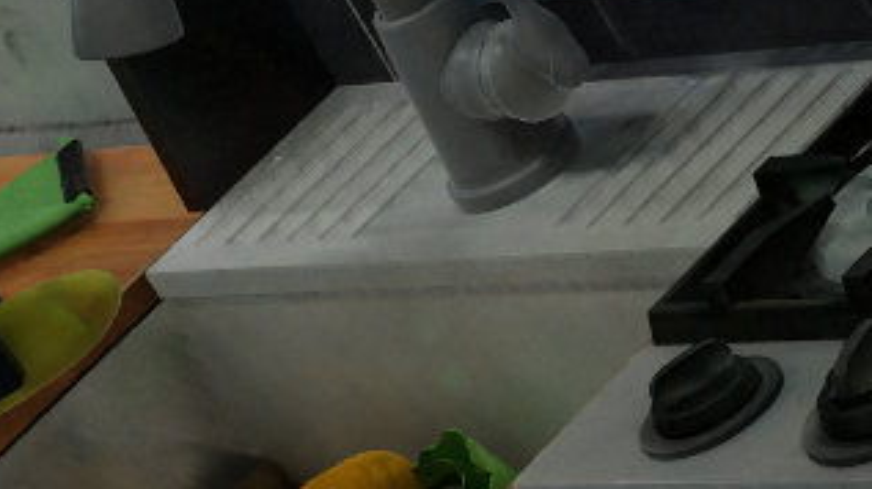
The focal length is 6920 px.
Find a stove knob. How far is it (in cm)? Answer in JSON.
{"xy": [689, 405], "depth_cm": 210.9}
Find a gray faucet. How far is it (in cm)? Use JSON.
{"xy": [116, 15], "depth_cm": 232.3}
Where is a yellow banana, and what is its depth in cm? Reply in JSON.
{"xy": [28, 320], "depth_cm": 234.8}
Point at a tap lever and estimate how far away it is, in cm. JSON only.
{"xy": [526, 86], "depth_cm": 235.3}
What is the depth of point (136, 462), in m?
2.509
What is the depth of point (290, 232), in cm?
247.7
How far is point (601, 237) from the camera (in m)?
2.324
